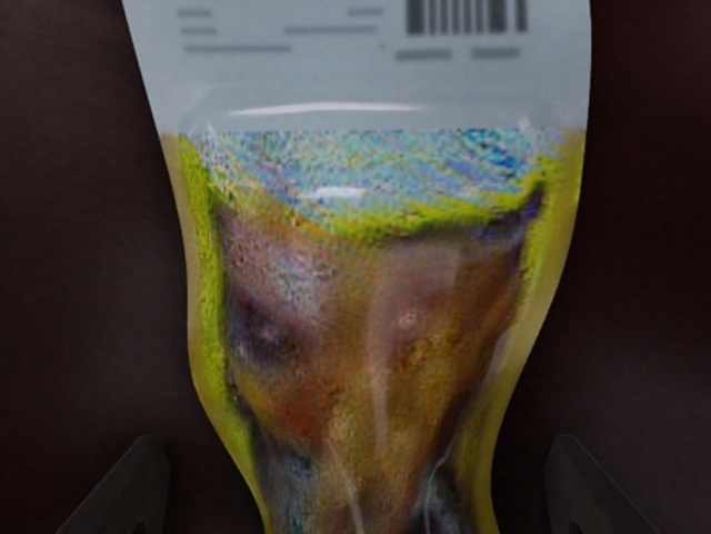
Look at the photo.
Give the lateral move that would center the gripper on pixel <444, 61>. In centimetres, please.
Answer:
1.5 centimetres to the right.
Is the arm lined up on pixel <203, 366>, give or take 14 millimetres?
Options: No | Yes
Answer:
No
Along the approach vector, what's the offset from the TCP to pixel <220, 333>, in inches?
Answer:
0.3 inches.
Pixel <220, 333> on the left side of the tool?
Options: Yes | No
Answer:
Yes
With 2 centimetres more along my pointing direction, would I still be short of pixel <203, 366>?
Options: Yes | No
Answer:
No
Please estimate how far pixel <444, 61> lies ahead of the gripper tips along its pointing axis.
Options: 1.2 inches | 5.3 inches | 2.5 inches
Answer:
1.2 inches
